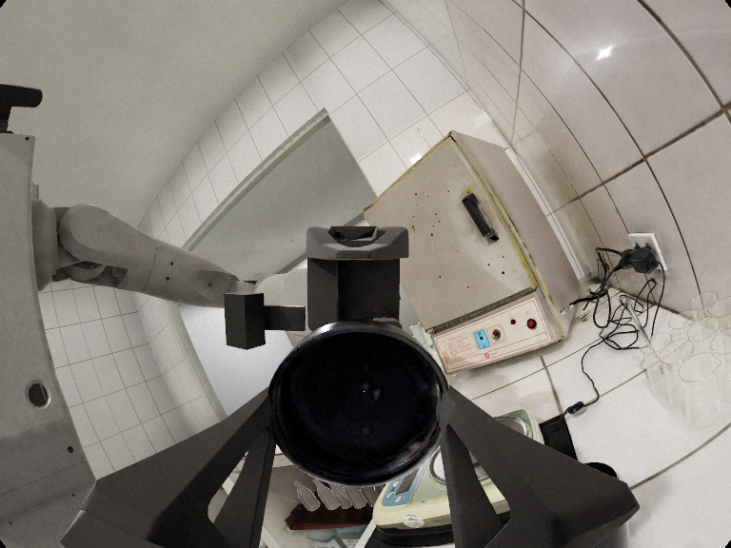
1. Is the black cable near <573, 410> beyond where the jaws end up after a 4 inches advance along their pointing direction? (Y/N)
Y
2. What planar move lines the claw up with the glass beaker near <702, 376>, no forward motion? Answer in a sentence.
To point right at the glass beaker near <702, 376>, I need to shift 14.5 inches right and 3.4 inches down.
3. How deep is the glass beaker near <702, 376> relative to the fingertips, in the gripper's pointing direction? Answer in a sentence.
The fingertips would come level with the glass beaker near <702, 376> after a forward move of 1.5 inches.
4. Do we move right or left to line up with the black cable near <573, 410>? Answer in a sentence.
Horizontally, the black cable near <573, 410> is offset from the gripper to the right.
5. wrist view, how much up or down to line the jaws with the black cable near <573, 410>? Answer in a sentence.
The TCP, moving up or down in the tool frame to center on the black cable near <573, 410>, needs to go 8.3 inches down.
